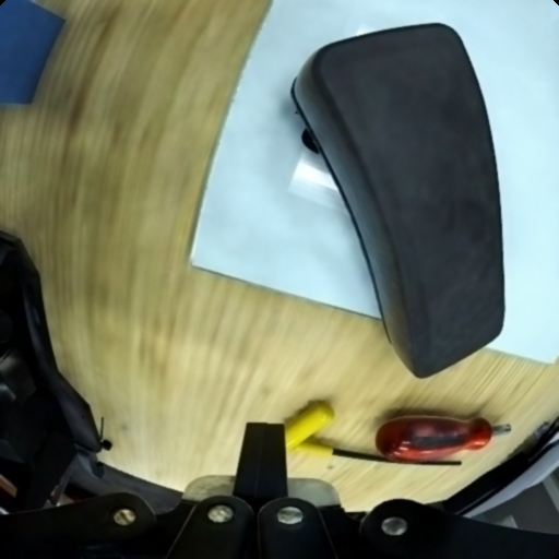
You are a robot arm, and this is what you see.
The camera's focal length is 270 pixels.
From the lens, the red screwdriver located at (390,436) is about 13.3 cm away.
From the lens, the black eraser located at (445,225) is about 6.7 cm away.
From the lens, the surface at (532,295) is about 11.5 cm away.
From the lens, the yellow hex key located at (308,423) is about 13.7 cm away.
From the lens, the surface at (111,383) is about 14.4 cm away.
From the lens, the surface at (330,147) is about 6.9 cm away.
